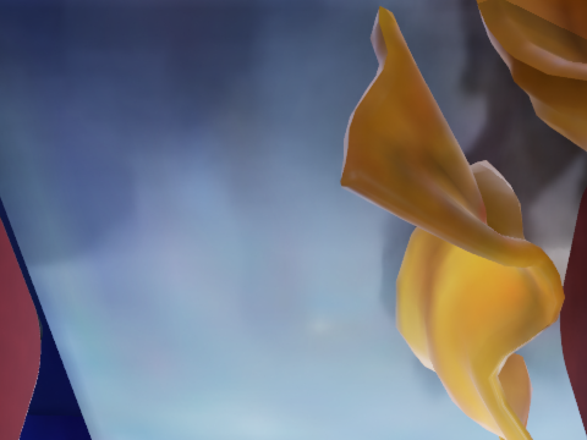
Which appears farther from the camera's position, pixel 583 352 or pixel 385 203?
pixel 583 352

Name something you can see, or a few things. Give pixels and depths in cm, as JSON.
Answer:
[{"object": "twisted yellow-orange strip", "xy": [468, 298], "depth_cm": 11.9}]

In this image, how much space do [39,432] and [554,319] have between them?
0.544 m

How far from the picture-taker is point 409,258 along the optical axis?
0.445ft

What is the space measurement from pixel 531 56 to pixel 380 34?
0.015 meters

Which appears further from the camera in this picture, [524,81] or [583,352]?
[583,352]

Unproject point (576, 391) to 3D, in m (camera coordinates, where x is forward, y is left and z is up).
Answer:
(0.111, -0.041, -0.025)

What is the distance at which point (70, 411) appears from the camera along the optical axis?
612 mm

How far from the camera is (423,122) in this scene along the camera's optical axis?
0.253ft

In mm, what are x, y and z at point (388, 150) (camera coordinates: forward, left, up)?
(74, -9, 7)

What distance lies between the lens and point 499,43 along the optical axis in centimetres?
6.9

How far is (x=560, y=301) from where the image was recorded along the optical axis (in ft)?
0.338

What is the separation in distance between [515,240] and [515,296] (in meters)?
0.018

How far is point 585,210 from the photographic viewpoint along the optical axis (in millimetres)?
104

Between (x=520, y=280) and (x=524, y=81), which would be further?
(x=520, y=280)

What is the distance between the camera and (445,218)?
80mm

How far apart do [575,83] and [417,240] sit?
0.074 m

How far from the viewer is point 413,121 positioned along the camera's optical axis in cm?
7.6
